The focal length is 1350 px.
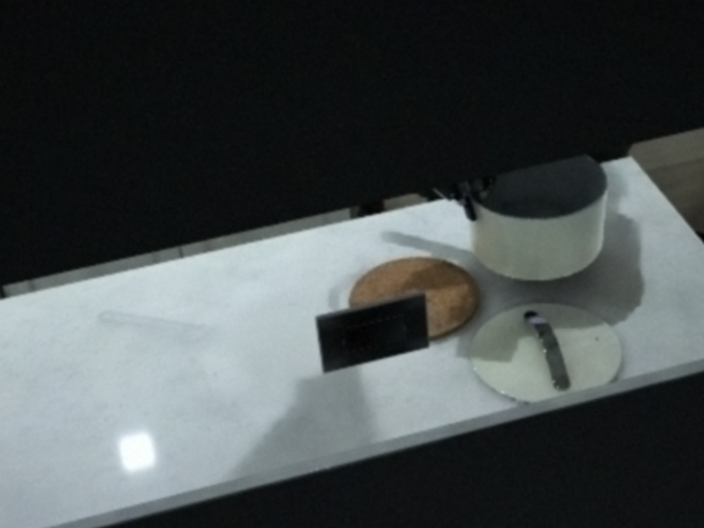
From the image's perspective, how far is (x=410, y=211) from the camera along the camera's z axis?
2.111m

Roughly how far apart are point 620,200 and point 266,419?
0.686m

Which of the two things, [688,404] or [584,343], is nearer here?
[688,404]

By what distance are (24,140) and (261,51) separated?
0.709 ft

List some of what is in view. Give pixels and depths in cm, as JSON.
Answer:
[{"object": "white pot lid", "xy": [586, 352], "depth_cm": 180.0}]

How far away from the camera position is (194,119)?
1179mm

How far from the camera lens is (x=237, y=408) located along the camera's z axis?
1.786 metres

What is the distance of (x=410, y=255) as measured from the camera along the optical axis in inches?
79.45

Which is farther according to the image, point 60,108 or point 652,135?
point 652,135

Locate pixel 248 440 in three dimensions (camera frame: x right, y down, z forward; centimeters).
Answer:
(-13.2, 22.7, 173.6)

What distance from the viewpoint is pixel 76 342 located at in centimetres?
192.8

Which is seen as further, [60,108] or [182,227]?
[182,227]

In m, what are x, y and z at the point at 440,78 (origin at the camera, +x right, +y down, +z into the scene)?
(0.081, -0.169, 1.220)

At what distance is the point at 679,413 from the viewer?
1564 mm

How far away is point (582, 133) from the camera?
129.7 centimetres

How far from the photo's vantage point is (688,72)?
4.224ft

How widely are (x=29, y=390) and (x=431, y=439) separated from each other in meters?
0.641

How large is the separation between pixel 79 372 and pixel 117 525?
47.5 centimetres
